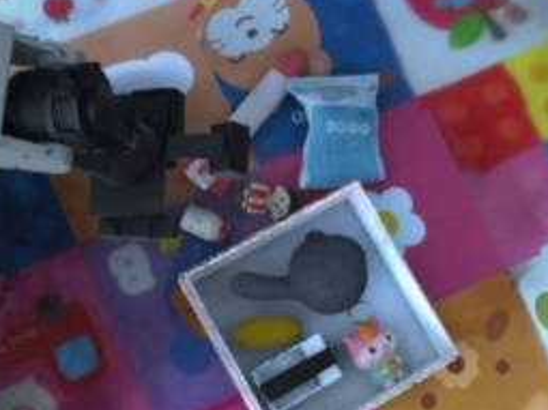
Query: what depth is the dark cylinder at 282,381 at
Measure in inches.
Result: 41.6
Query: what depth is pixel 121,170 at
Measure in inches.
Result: 35.5
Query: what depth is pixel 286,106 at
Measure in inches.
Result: 45.6
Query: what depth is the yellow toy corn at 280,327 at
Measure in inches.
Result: 42.4
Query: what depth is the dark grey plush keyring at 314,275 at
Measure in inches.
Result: 41.4
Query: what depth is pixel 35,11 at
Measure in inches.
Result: 45.6
